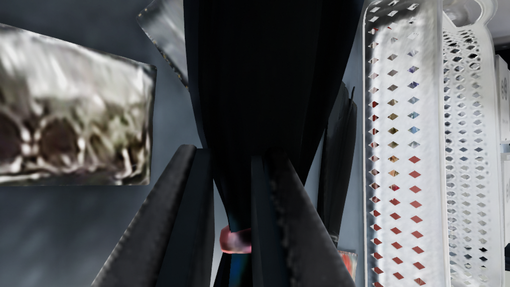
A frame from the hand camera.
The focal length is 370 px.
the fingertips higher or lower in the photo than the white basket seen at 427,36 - lower
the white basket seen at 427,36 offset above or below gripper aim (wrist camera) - up: 0.02 meters
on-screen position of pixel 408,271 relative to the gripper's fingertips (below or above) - below
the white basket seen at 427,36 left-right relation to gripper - right
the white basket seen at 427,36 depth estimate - 0.29 meters
